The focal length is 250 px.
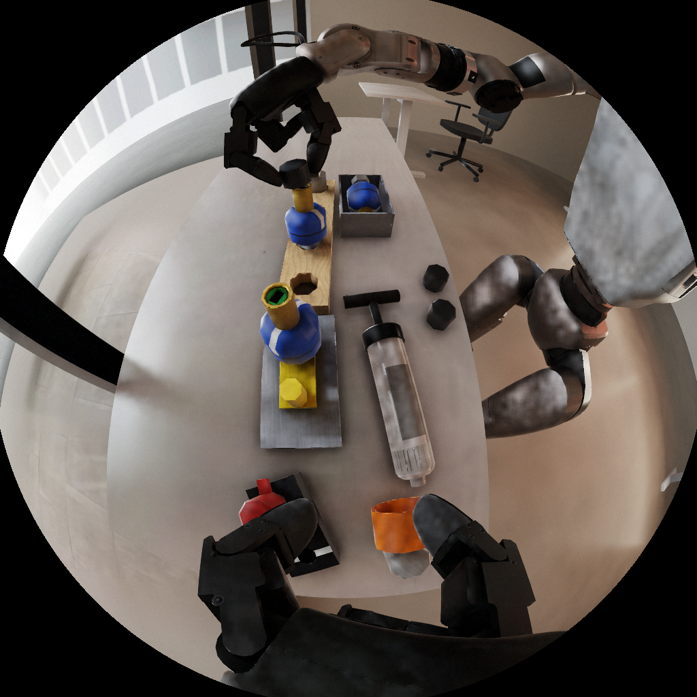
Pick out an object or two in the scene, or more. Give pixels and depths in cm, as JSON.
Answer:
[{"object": "vessel", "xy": [312, 218], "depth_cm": 23.6}, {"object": "dust cap", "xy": [434, 281], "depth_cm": 26.4}]

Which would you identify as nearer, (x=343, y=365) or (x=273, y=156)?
(x=343, y=365)

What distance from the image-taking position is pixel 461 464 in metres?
0.202

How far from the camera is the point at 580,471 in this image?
778 mm

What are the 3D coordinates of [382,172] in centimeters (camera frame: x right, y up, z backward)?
(7.0, 35.8, -41.0)

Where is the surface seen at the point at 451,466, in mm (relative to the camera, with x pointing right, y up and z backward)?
(98, -112, -201)

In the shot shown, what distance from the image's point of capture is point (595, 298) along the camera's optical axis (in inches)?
7.72

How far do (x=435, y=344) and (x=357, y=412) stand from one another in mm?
110

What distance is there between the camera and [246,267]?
297 millimetres

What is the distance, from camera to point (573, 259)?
225mm

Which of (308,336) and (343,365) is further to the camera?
(343,365)

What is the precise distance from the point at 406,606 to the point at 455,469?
103.1cm

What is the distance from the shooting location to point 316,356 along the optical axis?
0.226 meters

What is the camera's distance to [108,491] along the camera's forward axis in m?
0.166

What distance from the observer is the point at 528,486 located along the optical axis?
788 millimetres

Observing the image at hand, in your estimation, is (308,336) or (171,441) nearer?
(308,336)

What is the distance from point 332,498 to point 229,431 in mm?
117

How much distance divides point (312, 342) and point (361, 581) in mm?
225
